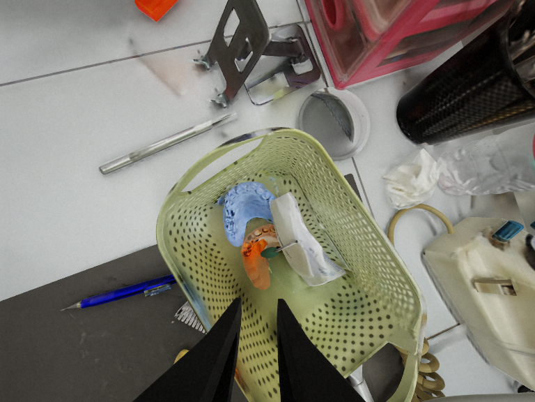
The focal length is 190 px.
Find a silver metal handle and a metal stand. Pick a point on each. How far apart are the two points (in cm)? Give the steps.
Silver metal handle: pixel (200, 130), depth ≈ 19.0 cm
Metal stand: pixel (243, 45), depth ≈ 16.5 cm
Difference in the image plane ≈ 8.1 cm
Depth difference = 19.0 − 16.5 = 2.5 cm
Distance = √(difference in the image plane² + depth difference²) = √(8.1² + 2.5²) = 8.5 cm
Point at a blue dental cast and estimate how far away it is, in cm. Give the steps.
Pixel: (246, 193)
Edges: (223, 224), (271, 193)
Span in pixels = √((271 − 223)² + (224 − 193)²) = 57 px
Physical span ≈ 5.4 cm
Distance from the camera = focal length × physical span / span in pixels = 190 × 5.4 / 57 = 18.0 cm
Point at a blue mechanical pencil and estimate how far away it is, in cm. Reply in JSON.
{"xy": [97, 300], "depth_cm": 17.0}
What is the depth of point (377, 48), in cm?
15.8
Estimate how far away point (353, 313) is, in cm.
16.6
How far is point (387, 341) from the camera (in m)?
0.128
